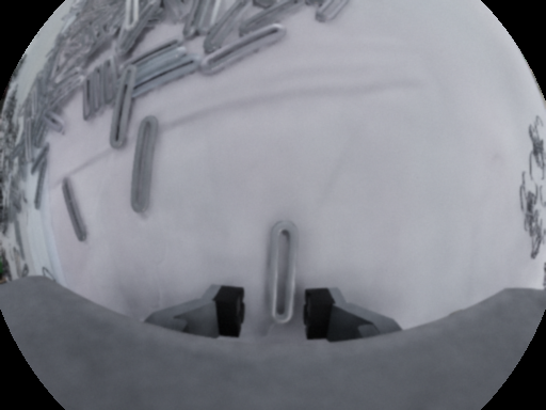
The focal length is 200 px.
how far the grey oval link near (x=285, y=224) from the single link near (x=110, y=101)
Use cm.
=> approx 15.0 cm
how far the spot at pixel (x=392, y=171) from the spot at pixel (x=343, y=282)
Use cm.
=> approx 6.8 cm
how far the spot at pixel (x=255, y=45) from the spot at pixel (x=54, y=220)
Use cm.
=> approx 22.9 cm
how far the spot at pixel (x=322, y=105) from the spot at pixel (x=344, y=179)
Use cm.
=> approx 4.3 cm
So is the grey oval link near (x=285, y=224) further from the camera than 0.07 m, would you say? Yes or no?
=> Yes.
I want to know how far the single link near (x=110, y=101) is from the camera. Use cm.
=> 9.8 cm.
